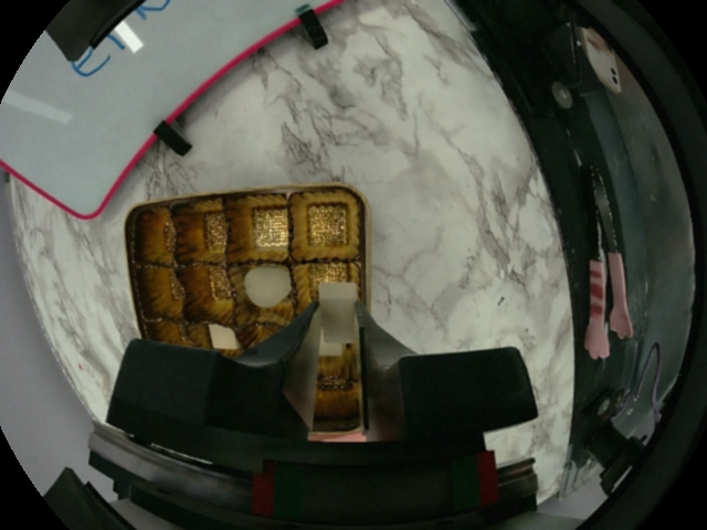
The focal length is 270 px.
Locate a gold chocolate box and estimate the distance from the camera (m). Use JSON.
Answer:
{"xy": [369, 218], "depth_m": 0.152}

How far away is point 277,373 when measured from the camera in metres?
0.064

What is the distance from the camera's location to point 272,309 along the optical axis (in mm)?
190

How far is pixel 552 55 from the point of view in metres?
0.159

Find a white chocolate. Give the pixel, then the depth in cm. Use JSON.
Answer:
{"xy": [346, 293], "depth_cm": 14.0}

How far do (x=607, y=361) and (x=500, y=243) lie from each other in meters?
0.296

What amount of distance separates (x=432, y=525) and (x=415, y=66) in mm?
270

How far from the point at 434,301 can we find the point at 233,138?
22.3cm

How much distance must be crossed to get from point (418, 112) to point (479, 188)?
8.4cm

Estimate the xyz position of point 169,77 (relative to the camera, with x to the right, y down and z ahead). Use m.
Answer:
(-0.144, -0.147, 0.138)

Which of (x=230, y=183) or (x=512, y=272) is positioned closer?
(x=230, y=183)

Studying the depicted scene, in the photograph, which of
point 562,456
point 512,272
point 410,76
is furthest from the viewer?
point 562,456

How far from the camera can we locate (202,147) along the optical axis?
7.59 inches

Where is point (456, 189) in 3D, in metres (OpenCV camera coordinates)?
(0.087, -0.064, 0.208)

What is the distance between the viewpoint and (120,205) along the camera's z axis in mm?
196

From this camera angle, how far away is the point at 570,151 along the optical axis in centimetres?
20.1

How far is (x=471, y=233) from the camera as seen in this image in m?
0.214

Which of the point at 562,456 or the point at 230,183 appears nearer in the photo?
the point at 230,183

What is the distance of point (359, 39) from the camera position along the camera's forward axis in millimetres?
181
